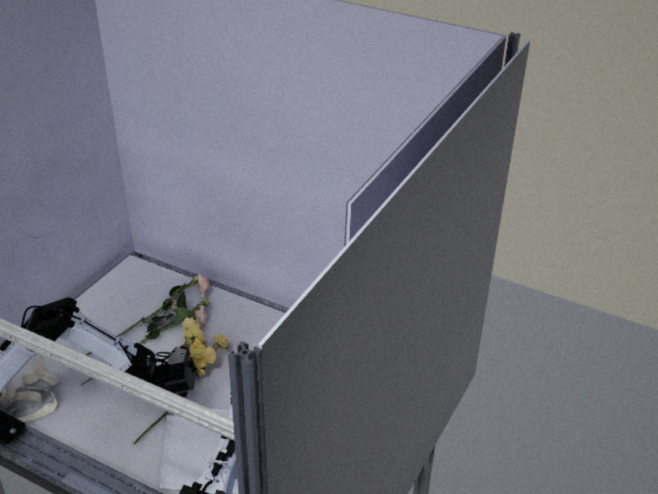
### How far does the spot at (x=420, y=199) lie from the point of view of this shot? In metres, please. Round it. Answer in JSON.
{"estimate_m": 1.4}

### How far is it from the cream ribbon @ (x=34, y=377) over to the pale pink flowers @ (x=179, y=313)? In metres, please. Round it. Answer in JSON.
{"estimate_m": 0.4}

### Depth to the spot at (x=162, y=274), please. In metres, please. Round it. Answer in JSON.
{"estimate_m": 2.7}

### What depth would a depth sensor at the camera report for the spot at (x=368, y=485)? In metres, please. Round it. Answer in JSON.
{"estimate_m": 1.7}

